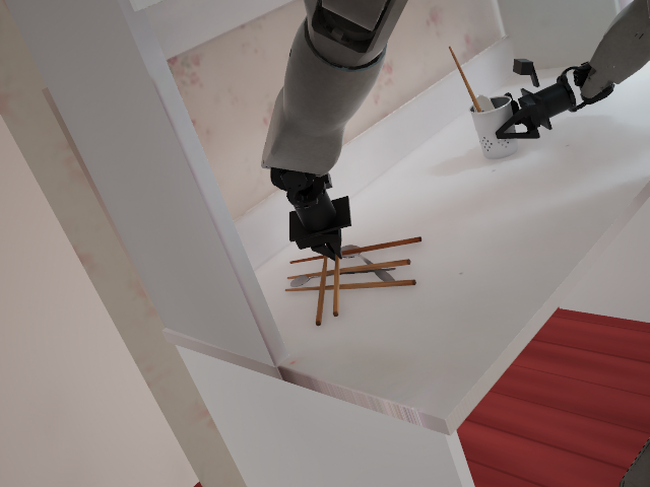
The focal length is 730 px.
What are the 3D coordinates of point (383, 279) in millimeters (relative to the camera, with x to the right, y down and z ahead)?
(92, 57, 1151)

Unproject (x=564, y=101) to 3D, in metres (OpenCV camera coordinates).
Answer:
(0.459, -0.272, 1.397)

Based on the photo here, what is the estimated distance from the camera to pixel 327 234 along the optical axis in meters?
1.156

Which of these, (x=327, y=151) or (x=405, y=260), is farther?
(x=405, y=260)

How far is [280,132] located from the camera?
3.056ft

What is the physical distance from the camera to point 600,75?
1.358 metres

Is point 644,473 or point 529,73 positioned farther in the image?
point 529,73

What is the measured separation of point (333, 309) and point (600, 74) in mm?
700

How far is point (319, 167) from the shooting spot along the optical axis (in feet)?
3.291

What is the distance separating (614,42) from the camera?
1.312 metres

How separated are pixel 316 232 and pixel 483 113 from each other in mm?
455

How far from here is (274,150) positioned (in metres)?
0.961

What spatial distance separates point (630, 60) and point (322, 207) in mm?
651

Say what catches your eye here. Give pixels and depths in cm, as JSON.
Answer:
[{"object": "brown chopstick", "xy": [337, 301], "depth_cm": 111.4}, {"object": "white utensil holder", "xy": [480, 120], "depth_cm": 139.6}]

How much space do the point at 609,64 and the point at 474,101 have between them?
251 mm

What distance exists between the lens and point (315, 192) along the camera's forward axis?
1109mm

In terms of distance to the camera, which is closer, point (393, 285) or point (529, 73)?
point (393, 285)

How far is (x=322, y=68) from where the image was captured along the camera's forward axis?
2.571 feet
